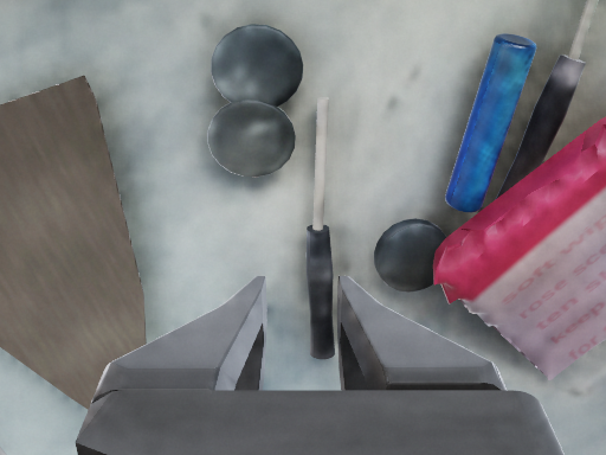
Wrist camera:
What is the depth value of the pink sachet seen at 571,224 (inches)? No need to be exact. Its depth is about 6 inches.
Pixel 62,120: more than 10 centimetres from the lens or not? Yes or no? Yes
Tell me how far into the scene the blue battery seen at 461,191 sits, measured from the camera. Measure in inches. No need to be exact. The camera is 6 inches from the blue battery seen at 461,191.
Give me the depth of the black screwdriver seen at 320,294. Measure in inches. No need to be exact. Somewhere near 7 inches.
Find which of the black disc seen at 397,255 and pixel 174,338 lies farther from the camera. The farther one is the black disc seen at 397,255.
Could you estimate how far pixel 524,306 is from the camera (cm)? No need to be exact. 17 centimetres.
